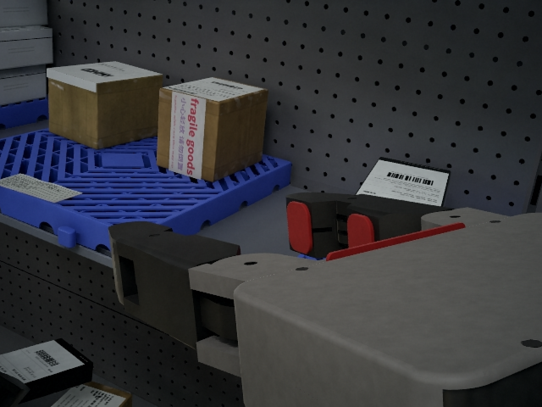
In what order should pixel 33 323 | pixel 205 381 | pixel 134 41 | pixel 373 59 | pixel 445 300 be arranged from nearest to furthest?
1. pixel 445 300
2. pixel 373 59
3. pixel 134 41
4. pixel 205 381
5. pixel 33 323

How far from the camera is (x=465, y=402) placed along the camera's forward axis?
0.15 meters

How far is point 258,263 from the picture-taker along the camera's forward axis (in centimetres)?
27.9

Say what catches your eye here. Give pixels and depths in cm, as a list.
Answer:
- small brown box (91, 118): 79.8 cm

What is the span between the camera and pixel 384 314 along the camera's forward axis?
19.7cm

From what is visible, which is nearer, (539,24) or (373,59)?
(539,24)

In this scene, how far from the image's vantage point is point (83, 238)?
2.089 feet

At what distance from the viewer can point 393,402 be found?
0.536 ft

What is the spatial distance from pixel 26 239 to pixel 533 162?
859 millimetres

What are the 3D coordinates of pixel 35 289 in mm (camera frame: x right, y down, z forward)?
(-423, 154, 1205)

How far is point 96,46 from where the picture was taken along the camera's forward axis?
955 millimetres

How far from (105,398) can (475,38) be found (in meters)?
0.72

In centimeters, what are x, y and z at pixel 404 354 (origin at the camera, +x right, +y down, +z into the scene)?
(3.3, 3.8, 16.5)

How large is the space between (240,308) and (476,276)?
0.269 ft

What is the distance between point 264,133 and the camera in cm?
85.5

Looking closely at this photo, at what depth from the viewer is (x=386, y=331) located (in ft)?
0.60

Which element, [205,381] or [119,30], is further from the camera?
[205,381]
